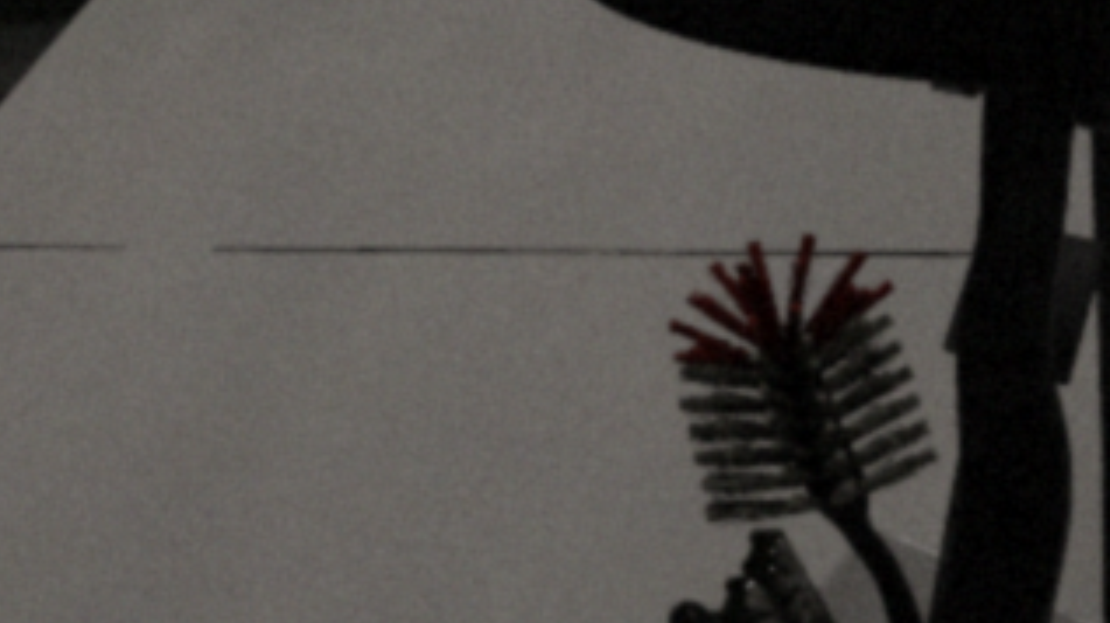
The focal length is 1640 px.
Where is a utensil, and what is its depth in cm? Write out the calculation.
Location: (803, 365)
Opposite edges: (704, 507), (937, 452)
Size in pixels = sqrt((937 - 704)^2 + (507 - 452)^2) = 239 px
True size: about 7.2 cm
Depth = focal length * true size / size in pixels = 1640 * 7.2 / 239 = 49.4 cm
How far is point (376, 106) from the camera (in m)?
1.091
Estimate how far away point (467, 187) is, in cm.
99.5
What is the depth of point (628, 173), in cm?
97.9
